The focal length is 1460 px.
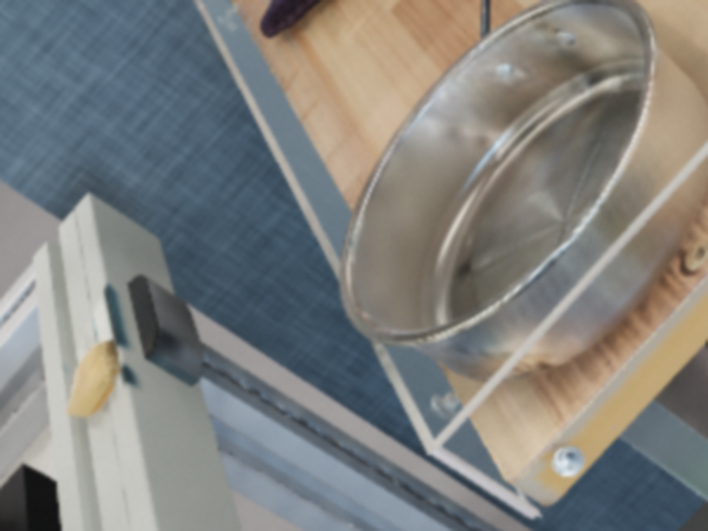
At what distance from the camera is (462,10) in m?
0.447

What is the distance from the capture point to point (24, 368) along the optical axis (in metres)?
0.650

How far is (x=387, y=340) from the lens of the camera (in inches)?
12.61

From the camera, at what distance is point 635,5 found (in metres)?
0.316

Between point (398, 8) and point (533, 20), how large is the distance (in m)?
0.137

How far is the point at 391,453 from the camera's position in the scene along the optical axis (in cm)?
129.4

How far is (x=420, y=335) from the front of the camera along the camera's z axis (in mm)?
311

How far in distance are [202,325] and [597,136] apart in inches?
55.10

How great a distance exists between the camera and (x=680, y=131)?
0.999ft

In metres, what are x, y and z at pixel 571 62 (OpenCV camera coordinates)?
(0.054, -0.051, 0.361)

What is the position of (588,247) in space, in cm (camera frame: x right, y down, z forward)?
(4.7, -0.4, 29.4)

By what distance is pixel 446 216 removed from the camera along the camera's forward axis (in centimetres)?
37.8

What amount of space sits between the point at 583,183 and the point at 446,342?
0.193 feet

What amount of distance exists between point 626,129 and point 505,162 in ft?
0.139

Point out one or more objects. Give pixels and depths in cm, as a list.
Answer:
- silver metal pot [548,167]: 36.1 cm
